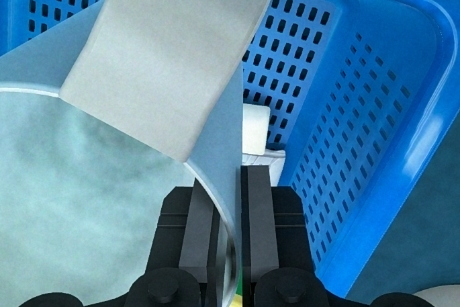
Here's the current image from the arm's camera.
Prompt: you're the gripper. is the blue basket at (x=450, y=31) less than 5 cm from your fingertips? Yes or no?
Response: No

